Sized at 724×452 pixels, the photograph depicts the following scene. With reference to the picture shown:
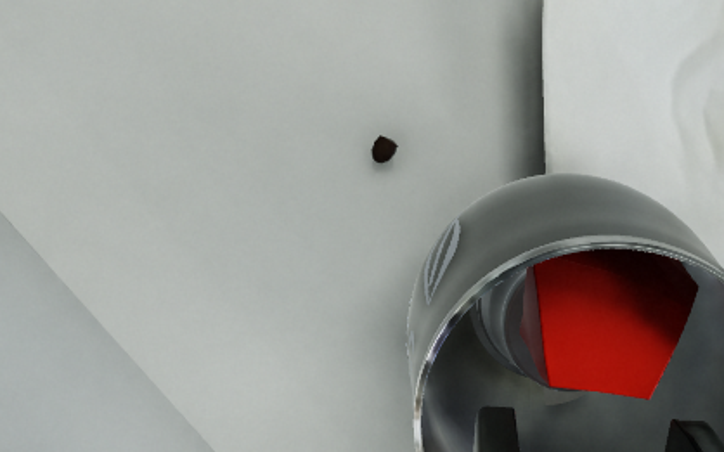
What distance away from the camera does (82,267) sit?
29.6cm

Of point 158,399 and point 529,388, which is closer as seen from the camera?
point 529,388

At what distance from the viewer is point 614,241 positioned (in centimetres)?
16.0

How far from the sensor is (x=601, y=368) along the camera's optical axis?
0.183 m

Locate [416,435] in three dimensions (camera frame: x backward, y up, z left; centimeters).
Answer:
(-17.1, -4.4, -1.1)

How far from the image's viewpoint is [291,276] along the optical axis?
0.288 metres

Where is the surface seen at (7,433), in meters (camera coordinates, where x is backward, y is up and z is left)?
(-0.225, -0.056, 0.094)

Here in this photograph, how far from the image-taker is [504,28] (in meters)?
0.267

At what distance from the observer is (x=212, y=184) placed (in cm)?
28.6

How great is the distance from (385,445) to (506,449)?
164 millimetres

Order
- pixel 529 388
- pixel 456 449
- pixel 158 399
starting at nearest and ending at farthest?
pixel 456 449 < pixel 529 388 < pixel 158 399

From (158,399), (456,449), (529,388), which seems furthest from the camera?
(158,399)

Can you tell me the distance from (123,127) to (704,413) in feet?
0.659

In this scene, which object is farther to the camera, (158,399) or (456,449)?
(158,399)

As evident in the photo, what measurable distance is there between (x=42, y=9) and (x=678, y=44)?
0.199 m

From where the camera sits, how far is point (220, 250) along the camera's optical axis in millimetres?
289

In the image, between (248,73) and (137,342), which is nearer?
(248,73)

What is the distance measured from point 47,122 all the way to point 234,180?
0.064 metres

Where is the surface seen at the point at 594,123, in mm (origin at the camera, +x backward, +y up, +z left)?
(-249, 30, -70)

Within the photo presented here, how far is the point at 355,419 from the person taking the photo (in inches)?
11.62

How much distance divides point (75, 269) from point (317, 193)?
8.9 cm

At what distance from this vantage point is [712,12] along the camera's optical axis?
0.818ft

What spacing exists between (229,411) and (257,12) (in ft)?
0.449
